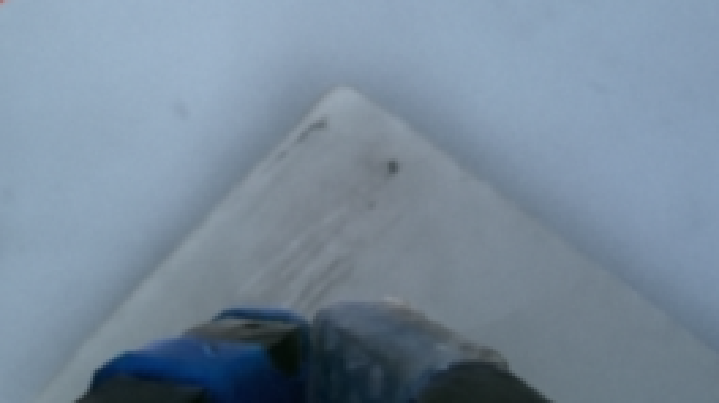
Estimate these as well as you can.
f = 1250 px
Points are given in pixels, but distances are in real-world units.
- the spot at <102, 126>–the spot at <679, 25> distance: 8.4 cm.
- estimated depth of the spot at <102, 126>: 17.0 cm.
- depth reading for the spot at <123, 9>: 17.8 cm.
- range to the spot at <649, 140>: 17.4 cm.
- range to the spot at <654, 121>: 17.6 cm.
